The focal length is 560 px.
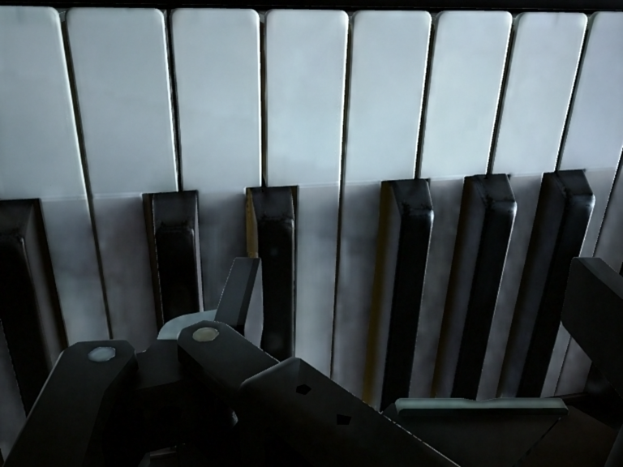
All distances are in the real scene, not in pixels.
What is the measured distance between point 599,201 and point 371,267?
0.082 metres

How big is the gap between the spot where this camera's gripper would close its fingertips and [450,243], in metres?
0.024

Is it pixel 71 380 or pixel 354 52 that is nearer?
pixel 71 380

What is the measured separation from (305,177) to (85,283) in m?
0.071

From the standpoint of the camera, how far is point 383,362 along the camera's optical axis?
0.614 feet

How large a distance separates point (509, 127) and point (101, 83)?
0.117m

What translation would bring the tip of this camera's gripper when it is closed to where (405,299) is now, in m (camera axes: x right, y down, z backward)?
(0.001, 0.010, -0.006)

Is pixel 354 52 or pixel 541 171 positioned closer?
pixel 354 52

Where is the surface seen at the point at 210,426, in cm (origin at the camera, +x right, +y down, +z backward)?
(-2.0, 3.8, -11.1)

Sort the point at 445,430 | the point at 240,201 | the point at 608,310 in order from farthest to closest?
the point at 240,201, the point at 608,310, the point at 445,430

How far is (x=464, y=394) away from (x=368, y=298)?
53 millimetres

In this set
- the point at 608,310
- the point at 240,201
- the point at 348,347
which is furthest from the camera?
the point at 348,347

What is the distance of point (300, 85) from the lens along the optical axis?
0.151 metres

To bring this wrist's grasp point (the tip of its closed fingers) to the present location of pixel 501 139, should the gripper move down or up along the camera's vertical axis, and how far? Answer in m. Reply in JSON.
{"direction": "up", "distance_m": 0.040}

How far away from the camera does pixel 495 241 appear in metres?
0.173

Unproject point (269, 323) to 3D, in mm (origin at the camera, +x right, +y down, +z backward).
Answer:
(-13, 28, -170)

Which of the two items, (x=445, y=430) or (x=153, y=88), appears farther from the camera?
(x=153, y=88)

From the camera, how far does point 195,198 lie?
0.510 ft

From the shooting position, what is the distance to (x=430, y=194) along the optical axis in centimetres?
17.4

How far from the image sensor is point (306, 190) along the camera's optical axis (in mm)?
165

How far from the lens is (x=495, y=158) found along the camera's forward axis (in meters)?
0.173

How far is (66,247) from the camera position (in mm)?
157

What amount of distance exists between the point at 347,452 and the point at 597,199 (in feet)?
0.497

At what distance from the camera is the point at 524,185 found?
180mm

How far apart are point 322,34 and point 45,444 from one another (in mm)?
114

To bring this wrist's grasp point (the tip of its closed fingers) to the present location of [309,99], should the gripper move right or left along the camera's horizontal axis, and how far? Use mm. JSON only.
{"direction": "left", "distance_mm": 29}

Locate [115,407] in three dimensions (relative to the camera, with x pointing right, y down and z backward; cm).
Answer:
(-3.6, 3.2, -10.2)
